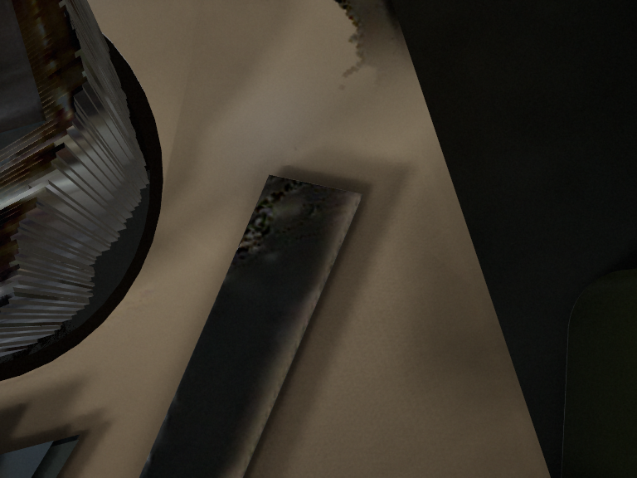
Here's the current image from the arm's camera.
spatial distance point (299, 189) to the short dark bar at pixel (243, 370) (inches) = 1.9
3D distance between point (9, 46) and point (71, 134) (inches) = 0.7
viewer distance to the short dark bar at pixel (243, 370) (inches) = 9.5
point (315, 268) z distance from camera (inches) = 9.6
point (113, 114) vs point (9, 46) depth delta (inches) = 1.7
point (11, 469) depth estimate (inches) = 9.3
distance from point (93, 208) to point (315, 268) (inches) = 2.3
